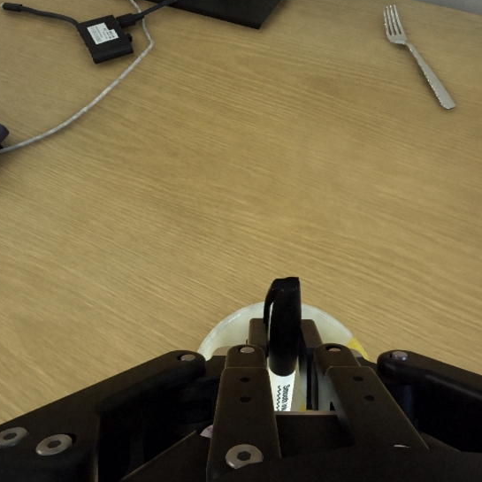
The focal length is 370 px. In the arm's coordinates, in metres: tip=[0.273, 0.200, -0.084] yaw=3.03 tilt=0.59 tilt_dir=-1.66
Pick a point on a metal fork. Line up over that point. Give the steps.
Metal fork: pixel (443, 95)
Spot straight below the gripper: (279, 347)
Error right in the image: about 0.214 m
Error up in the image: about 0.329 m
Image right, in the arm's axes = (cos(yaw), sin(yaw)) = (cos(3.03), sin(3.03)) = (-0.994, 0.111)
Image up, in the arm's axes = (-sin(yaw), cos(yaw)) = (-0.111, -0.994)
Move = error right * image right + error up * image up = 0.214 * (-0.994, 0.111) + 0.329 * (-0.111, -0.994) = (-0.249, -0.303) m
Goal = tip + move = (0.273, 0.200) + (-0.249, -0.303) = (0.024, -0.103) m
Length of the move = sqrt((-0.249)^2 + (-0.303)^2) = 0.392 m
Already lined up (within 0.02 m)? 0.392 >= 0.02, so no
